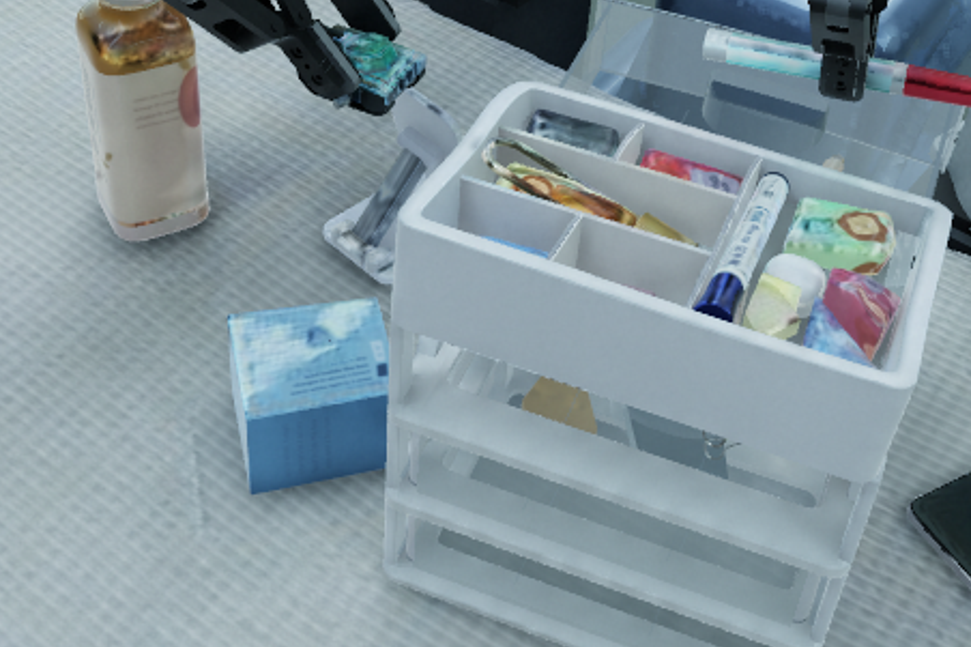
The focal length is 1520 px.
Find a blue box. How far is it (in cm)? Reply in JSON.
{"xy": [316, 353], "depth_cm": 79.7}
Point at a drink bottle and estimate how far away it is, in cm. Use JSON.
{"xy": [132, 183], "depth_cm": 90.2}
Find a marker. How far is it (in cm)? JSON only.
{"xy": [776, 50], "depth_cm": 76.1}
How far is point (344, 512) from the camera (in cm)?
79.7
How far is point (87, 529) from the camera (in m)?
0.775
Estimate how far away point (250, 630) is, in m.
0.739
